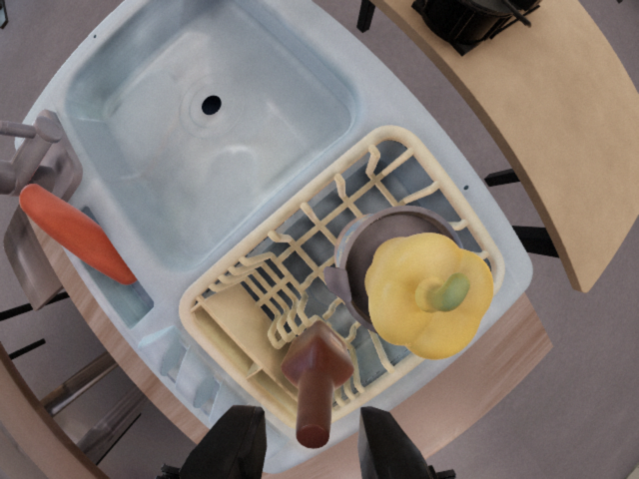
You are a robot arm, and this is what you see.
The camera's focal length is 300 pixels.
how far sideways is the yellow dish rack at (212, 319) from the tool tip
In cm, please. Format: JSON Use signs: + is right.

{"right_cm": -7.2}

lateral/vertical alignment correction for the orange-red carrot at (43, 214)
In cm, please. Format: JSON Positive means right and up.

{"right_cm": -17.7, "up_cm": 9.4}

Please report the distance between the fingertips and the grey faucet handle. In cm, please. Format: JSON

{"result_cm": 22.2}

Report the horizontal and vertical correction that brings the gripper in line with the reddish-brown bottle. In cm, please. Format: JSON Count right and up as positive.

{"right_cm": 0.1, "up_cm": 0.5}

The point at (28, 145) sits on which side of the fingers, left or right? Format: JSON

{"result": "left"}

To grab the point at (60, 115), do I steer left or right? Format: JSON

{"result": "left"}

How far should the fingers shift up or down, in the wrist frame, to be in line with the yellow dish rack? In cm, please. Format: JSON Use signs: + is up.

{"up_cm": 1.7}

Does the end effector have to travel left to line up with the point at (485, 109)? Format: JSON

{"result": false}

